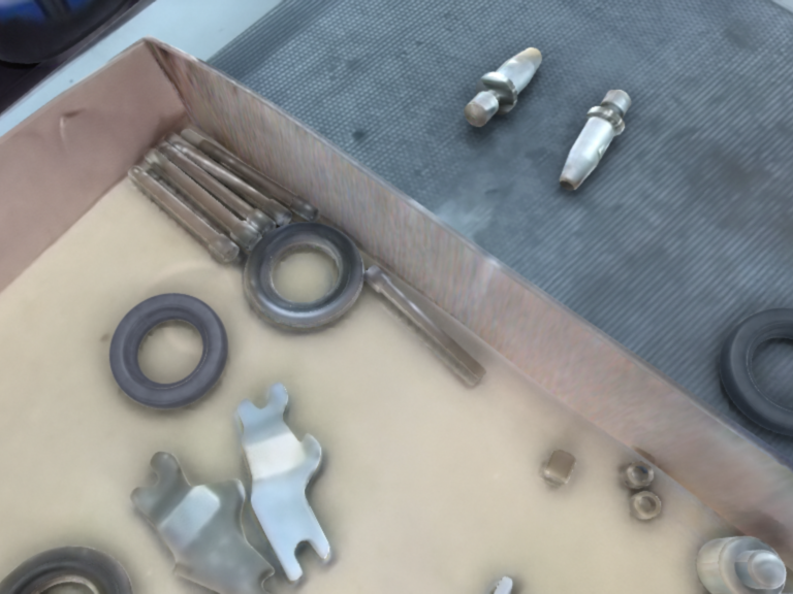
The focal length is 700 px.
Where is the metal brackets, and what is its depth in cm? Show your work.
Location: (212, 552)
Opposite edges: (170, 550), (243, 504)
Span in pixels = sqrt((243 - 170)**2 + (550 - 504)**2) = 86 px
True span ~ 2.8 cm
Distance = focal length * true span / span in pixels = 700 * 2.8 / 86 = 22.8 cm
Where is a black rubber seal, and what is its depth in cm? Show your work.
Location: (734, 350)
Opposite edges: (791, 308), (791, 436)
Span in pixels = 436 - 308 = 128 px
True span ~ 4.5 cm
Distance = focal length * true span / span in pixels = 700 * 4.5 / 128 = 24.6 cm
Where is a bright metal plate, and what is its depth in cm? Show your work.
Location: (284, 484)
Opposite edges: (271, 385), (302, 575)
Span in pixels = sqrt((302 - 271)**2 + (575 - 385)**2) = 193 px
True span ~ 6.4 cm
Distance = focal length * true span / span in pixels = 700 * 6.4 / 193 = 23.2 cm
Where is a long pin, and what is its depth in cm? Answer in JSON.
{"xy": [224, 253], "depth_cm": 27.1}
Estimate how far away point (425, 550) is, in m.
0.233
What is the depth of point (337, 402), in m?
0.254
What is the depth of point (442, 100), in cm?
30.0
